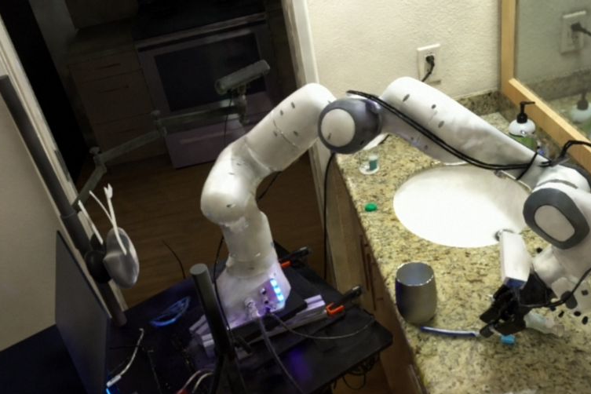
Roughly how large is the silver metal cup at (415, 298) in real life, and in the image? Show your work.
Real span ≈ 12.8 cm
Edge pixels: (415, 261), (415, 322)
Span in the image = 322 - 261 = 61 px
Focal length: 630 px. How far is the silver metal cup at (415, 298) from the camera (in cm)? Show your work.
Depth = focal length * real span / span in the image = 630 * 12.8 / 61 = 132.2 cm
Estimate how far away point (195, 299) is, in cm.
174.4
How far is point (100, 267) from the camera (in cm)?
156.1
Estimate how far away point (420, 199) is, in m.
1.876
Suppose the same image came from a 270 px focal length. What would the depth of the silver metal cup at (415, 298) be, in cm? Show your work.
Depth = focal length * real span / span in the image = 270 * 12.8 / 61 = 56.7 cm
